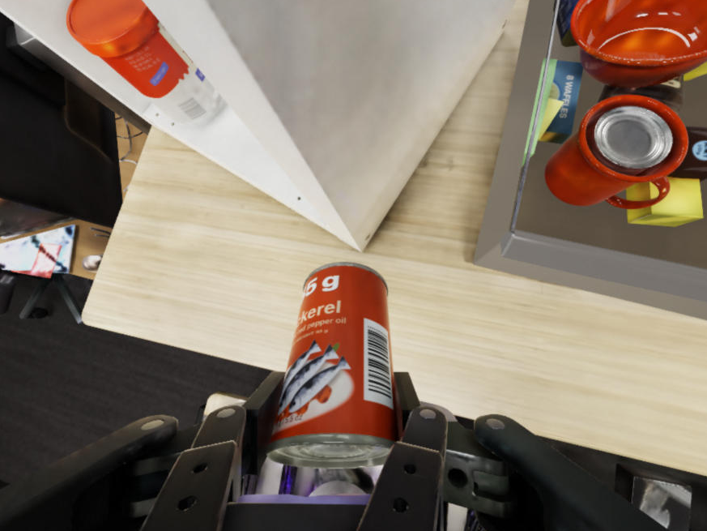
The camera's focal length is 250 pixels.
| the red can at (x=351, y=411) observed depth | 0.092 m |
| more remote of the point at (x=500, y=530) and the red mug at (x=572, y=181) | The red mug at (x=572, y=181) |
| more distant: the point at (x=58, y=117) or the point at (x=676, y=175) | The point at (x=58, y=117) |
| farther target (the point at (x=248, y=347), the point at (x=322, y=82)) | The point at (x=248, y=347) |
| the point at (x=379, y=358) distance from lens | 0.112 m |
